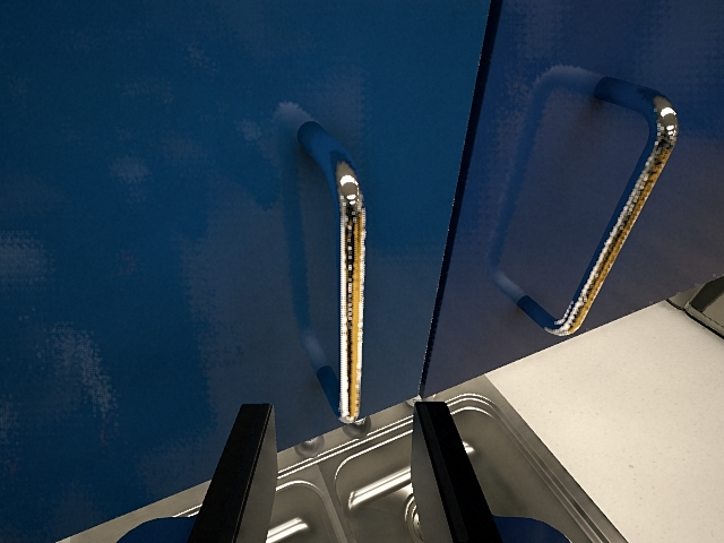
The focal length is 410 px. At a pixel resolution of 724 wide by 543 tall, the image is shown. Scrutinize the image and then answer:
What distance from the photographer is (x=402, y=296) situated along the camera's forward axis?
165 millimetres

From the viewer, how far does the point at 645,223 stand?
0.217 meters

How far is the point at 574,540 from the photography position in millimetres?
717

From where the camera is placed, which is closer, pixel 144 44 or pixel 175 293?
pixel 144 44

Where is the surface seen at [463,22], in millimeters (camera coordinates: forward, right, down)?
(108, 26, -66)

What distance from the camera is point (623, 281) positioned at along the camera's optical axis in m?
0.248

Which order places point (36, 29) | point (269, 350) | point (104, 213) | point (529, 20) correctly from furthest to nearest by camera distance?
point (269, 350) > point (529, 20) > point (104, 213) > point (36, 29)

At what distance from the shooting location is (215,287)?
0.403 feet

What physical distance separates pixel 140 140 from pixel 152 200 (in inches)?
0.60

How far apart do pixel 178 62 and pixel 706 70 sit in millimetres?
194

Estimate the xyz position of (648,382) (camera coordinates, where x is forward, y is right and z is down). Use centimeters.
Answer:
(92.5, 62.9, 24.6)

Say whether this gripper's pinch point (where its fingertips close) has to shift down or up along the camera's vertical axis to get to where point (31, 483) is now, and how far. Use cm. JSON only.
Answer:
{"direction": "down", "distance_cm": 3.5}

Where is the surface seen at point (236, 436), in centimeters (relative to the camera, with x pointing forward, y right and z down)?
(7.9, -2.5, 3.2)

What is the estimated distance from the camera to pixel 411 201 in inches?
5.40

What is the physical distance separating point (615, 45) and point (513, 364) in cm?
90.5

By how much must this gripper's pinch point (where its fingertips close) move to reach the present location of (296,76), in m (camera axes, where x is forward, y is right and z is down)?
(0.003, -0.012, -0.086)

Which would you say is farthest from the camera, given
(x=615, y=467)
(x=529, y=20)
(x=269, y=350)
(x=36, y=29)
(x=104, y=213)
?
(x=615, y=467)

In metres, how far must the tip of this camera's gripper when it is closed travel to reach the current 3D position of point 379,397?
0.114

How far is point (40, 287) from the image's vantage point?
0.099 meters

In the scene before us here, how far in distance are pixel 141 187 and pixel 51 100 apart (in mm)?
24

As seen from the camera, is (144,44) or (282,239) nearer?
(144,44)

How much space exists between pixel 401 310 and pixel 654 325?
1.154m

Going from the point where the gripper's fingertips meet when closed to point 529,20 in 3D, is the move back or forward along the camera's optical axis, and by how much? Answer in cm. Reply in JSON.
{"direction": "forward", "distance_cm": 2.3}

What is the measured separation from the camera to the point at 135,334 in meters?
0.120

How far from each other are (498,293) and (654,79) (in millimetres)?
100

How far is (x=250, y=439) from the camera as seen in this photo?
0.252ft

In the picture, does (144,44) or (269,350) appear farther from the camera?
(269,350)
